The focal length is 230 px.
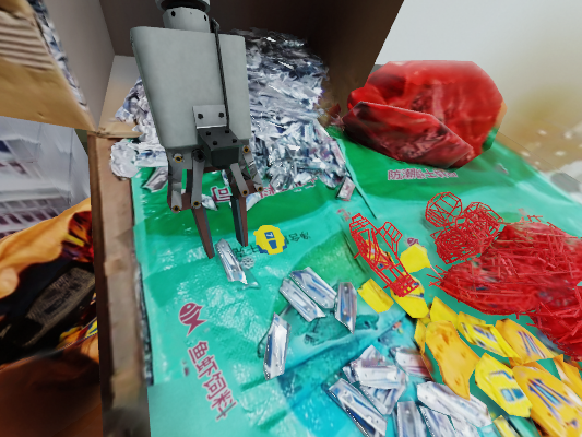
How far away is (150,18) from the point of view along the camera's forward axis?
505 millimetres

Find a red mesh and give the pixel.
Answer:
(496,224)

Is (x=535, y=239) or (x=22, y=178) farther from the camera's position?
(x=22, y=178)

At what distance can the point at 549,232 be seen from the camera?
1.232ft

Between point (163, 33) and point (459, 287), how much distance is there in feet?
1.308

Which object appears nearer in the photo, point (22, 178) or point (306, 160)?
point (306, 160)

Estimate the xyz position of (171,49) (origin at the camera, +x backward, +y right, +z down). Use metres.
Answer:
(-0.162, -0.089, -0.124)

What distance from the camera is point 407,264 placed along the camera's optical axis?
1.134 ft

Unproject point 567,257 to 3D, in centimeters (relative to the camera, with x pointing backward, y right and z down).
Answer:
(-35.0, 38.1, 5.3)

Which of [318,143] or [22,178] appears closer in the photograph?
[318,143]

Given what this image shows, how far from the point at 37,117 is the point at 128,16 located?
35.6cm

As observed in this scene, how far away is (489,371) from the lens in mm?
262

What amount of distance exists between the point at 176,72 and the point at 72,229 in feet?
1.508

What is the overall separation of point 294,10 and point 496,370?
82.9 cm

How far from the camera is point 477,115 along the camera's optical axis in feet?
1.752

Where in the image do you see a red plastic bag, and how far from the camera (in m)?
[428, 126], 0.419 m

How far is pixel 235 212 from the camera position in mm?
258

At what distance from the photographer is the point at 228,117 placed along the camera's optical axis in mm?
197

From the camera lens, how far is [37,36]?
250mm
